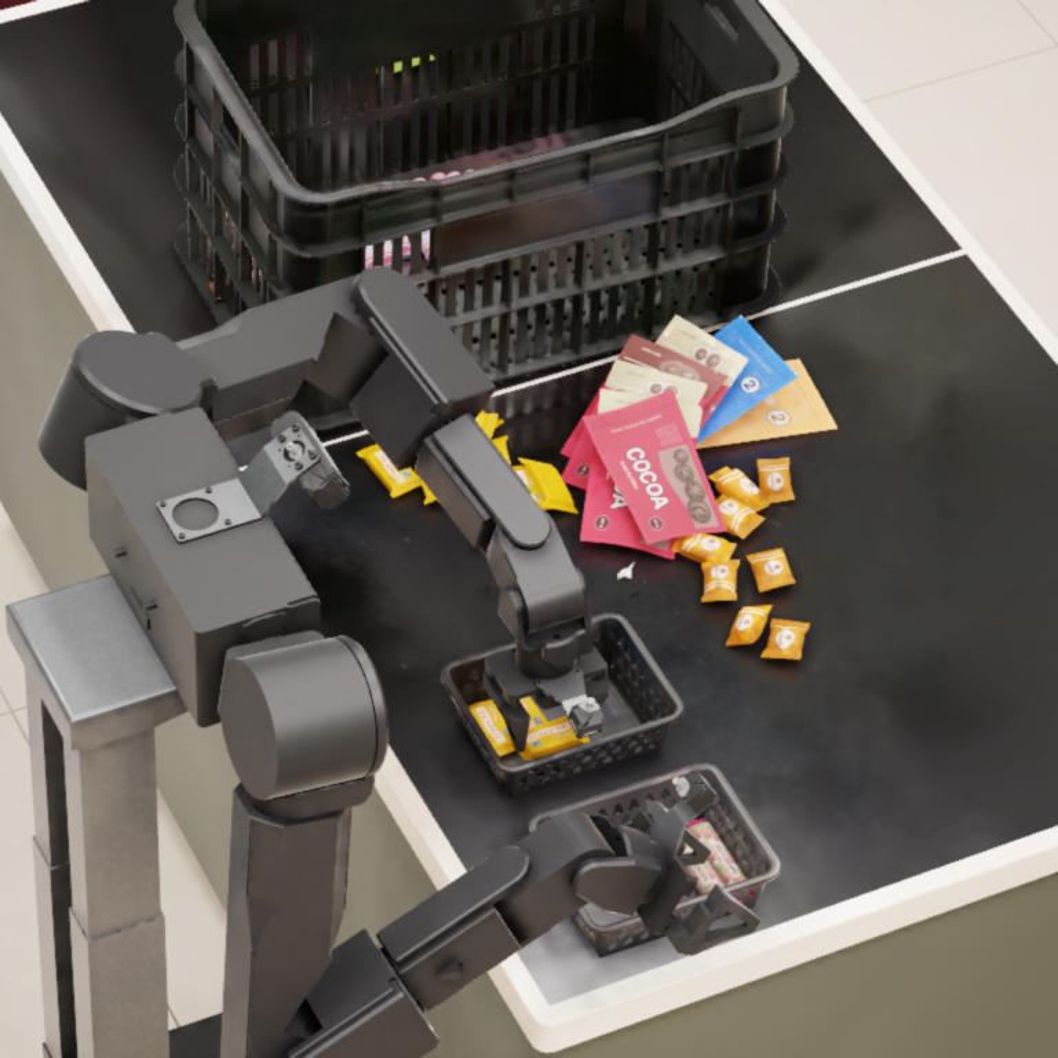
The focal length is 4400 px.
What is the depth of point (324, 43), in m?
4.70
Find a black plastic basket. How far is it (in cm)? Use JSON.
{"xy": [521, 779], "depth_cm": 419.3}
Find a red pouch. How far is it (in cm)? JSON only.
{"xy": [652, 469], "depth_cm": 447.6}
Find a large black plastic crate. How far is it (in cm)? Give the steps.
Location: (571, 183)
Edges: (181, 192), (775, 192)
Apparent size = 775 - 181 = 594 px
Actual size ≈ 63.2 cm
Depth = focal length * actual size / apparent size = 4400 * 63.2 / 594 = 468.1 cm
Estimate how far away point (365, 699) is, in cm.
363.5
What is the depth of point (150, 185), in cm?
486.7
